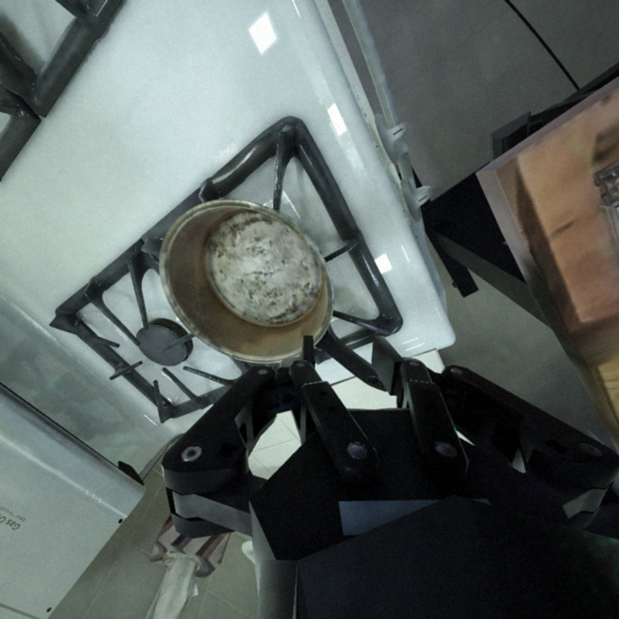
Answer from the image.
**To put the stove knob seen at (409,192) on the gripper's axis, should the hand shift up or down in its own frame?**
To aim directly at the stove knob seen at (409,192), the end effector must shift, in its own frame, up.

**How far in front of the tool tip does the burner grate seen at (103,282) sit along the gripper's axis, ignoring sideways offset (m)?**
About 0.191 m, forward only.

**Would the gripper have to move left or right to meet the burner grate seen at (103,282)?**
It's left for the burner grate seen at (103,282).

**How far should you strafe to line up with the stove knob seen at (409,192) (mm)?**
About 97 mm right.

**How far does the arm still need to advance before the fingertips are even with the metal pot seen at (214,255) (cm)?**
12.5 cm from the fingertips.

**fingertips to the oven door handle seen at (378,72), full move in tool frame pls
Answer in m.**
The fingertips will meet the oven door handle seen at (378,72) after a gripper-frame move of 0.071 m right, 0.269 m up and 0.229 m forward.

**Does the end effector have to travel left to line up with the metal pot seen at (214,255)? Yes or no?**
Yes.

